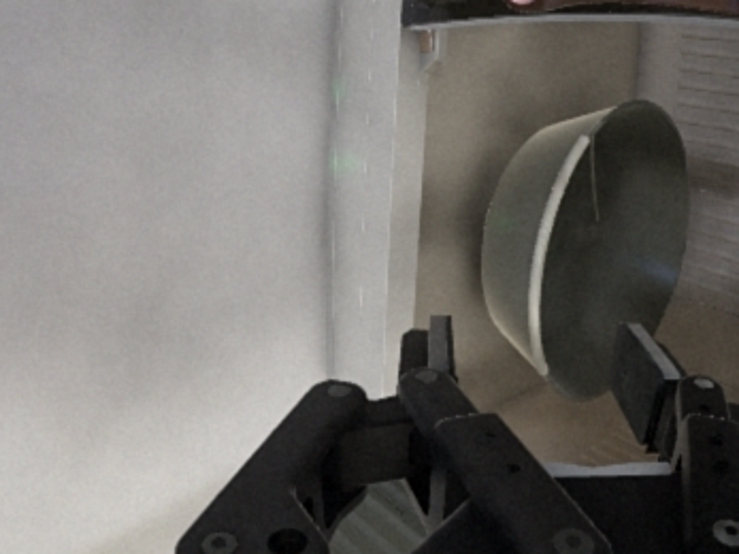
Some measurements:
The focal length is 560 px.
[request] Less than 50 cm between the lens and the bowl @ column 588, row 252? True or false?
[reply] true
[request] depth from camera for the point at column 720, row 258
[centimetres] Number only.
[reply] 35.9
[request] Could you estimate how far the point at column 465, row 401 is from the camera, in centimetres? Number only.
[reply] 10.8
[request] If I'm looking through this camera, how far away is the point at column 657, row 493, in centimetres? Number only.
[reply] 8.2
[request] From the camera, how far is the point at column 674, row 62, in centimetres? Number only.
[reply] 36.6
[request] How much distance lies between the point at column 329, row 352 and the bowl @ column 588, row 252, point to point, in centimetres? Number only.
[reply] 20.1
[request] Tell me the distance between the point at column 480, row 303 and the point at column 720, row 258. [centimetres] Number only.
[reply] 19.3
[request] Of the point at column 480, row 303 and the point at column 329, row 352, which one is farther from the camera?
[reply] point at column 480, row 303
